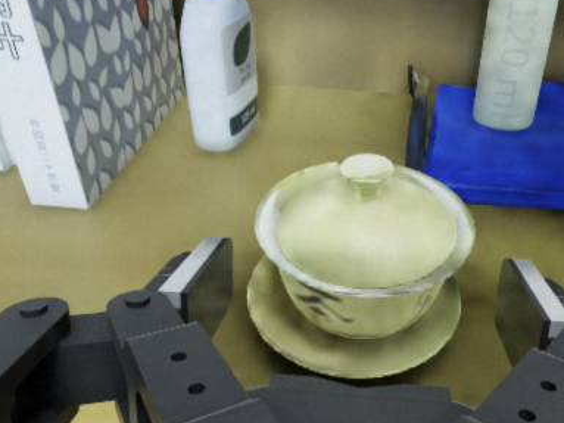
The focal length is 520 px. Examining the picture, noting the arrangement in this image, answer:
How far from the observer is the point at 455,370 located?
0.719ft

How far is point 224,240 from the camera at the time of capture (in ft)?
0.487

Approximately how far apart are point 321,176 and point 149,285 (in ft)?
0.411

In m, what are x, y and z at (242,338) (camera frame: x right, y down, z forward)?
(-0.017, 0.057, 0.241)

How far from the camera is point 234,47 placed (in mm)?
341

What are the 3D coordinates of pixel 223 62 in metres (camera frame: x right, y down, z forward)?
(-0.037, -0.095, 0.336)

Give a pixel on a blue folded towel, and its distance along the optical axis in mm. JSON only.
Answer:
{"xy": [527, 165], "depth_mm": 305}

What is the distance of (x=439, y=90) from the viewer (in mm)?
415

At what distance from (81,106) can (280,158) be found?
0.128 metres

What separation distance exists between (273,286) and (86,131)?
0.150 m

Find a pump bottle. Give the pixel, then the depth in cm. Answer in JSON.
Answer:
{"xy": [513, 75], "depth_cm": 34.6}

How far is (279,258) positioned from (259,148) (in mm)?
198

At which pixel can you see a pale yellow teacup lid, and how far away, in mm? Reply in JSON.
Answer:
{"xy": [339, 217], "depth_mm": 198}

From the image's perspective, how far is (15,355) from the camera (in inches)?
3.78

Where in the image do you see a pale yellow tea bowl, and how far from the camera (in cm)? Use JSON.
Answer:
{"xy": [360, 320], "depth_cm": 19.5}

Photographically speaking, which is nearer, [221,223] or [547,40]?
[221,223]

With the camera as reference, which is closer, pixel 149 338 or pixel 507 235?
pixel 149 338

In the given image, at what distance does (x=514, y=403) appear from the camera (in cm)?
7.3

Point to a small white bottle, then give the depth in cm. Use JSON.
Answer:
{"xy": [231, 74], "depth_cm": 34.5}

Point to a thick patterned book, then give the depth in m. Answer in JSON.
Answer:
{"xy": [58, 12], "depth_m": 0.276}

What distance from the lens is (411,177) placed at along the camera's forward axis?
0.236 metres

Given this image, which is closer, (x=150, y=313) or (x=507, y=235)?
(x=150, y=313)

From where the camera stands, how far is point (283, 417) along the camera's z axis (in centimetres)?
8.1
